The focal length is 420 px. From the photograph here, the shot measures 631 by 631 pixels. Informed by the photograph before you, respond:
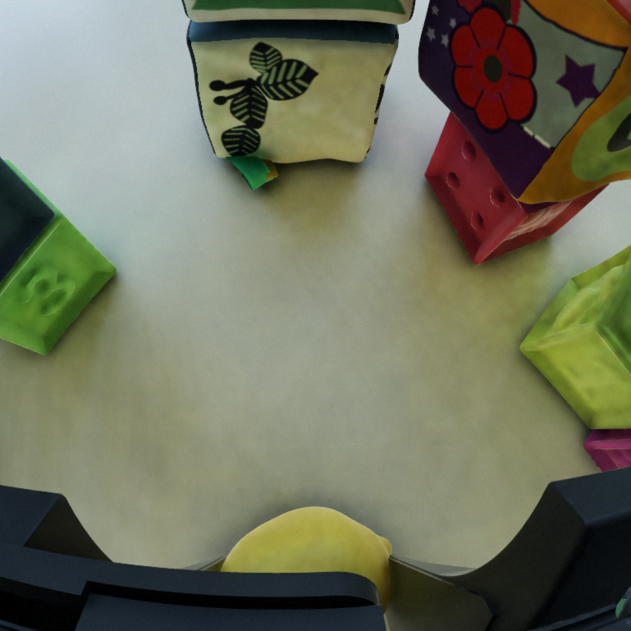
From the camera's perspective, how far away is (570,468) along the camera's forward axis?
16.2cm

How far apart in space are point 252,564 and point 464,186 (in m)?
0.171

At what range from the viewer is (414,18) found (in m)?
0.242

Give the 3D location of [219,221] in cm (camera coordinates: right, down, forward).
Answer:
(-4.4, -4.5, 18.9)

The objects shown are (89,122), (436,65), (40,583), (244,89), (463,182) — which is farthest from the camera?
(89,122)

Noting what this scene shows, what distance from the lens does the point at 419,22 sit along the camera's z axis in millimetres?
240

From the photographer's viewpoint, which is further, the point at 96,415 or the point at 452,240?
the point at 452,240

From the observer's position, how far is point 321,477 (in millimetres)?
159

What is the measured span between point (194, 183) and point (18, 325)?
107 millimetres

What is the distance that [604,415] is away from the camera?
0.155 meters

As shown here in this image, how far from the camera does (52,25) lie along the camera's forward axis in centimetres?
24.2

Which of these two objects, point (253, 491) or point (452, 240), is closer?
point (253, 491)

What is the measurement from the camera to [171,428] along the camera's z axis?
0.162 metres

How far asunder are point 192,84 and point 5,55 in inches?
8.05

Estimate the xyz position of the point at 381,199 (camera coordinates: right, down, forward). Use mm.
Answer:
(32, -56, 195)

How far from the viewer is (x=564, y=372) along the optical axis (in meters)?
0.163

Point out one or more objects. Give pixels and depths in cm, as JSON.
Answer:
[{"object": "numbered cube", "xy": [569, 26], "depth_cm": 7.1}, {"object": "yellow green block", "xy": [601, 326], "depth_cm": 12.3}]

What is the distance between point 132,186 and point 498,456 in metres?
0.218
